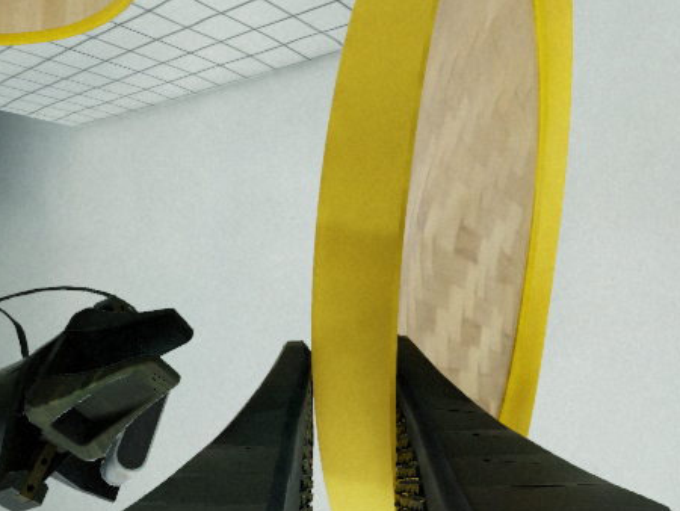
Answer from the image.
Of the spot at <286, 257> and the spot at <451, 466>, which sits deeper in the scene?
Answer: The spot at <286, 257>
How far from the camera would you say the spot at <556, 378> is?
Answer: 386 mm
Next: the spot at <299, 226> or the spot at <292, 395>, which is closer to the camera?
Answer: The spot at <292, 395>
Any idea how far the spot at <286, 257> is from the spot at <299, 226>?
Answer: 39 mm
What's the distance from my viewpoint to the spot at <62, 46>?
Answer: 514 mm
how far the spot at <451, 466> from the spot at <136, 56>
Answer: 578 mm
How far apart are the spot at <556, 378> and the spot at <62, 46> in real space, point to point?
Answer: 551 mm
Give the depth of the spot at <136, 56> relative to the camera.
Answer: 539 mm
